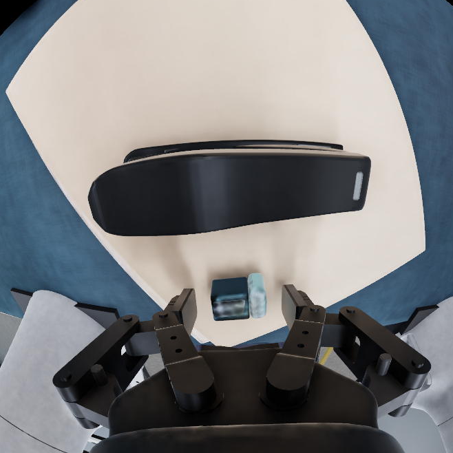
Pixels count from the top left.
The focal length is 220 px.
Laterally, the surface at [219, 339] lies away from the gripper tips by 1.7 centimeters to the left.
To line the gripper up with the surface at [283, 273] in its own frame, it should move 3.2 centimeters to the right and 1.7 centimeters up.
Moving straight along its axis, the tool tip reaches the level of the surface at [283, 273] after 0.8 centimeters.
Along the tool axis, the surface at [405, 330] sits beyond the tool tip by 4.8 centimeters.
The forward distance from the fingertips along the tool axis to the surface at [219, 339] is 3.4 centimeters.
